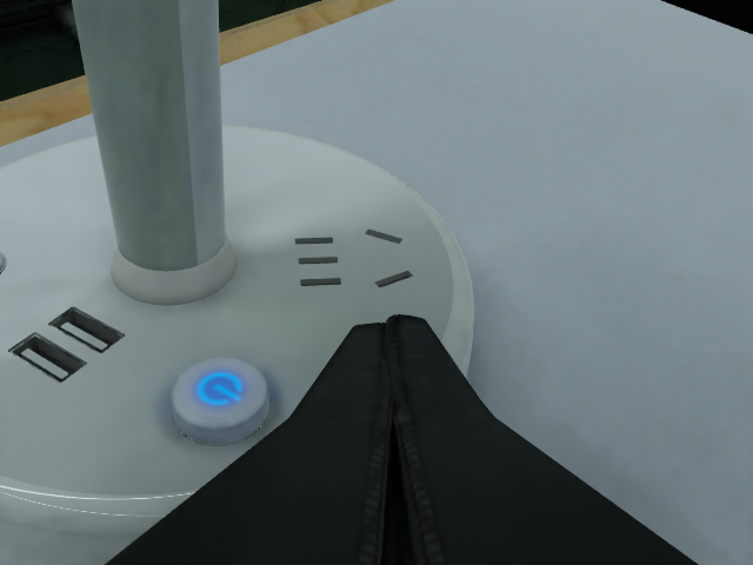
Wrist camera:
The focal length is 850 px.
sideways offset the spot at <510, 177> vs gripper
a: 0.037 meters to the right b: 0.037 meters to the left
a
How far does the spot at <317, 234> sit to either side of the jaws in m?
0.014 meters to the left.
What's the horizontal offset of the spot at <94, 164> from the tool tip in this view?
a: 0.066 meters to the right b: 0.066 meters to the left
b
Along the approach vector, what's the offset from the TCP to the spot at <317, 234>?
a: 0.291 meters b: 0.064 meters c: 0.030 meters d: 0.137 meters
b
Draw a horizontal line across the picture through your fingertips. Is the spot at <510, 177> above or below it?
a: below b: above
b
